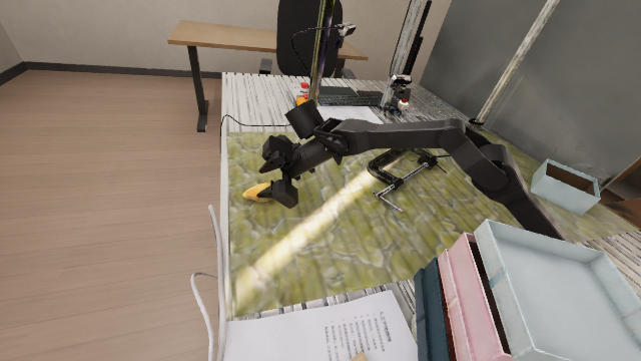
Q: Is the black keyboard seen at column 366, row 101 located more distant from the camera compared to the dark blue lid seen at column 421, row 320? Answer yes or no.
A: Yes.
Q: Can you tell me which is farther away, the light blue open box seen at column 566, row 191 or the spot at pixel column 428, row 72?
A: The spot at pixel column 428, row 72.
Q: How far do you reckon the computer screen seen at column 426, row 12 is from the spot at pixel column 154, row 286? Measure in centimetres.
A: About 166.2cm.
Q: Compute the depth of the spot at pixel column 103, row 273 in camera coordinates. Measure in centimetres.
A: About 115.5cm.
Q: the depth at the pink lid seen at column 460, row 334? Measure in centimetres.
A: About 29.4cm.
